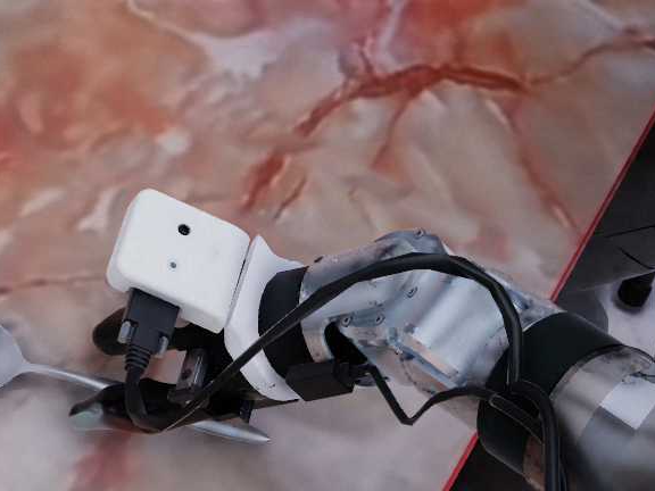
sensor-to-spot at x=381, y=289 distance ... 1.17 m.
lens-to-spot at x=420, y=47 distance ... 1.44 m.
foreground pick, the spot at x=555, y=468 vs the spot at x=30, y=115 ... The spot at x=555, y=468.
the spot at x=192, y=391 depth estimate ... 1.21 m.
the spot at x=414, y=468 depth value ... 1.31 m.
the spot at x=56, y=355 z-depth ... 1.32 m.
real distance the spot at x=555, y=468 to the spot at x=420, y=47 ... 0.42 m.
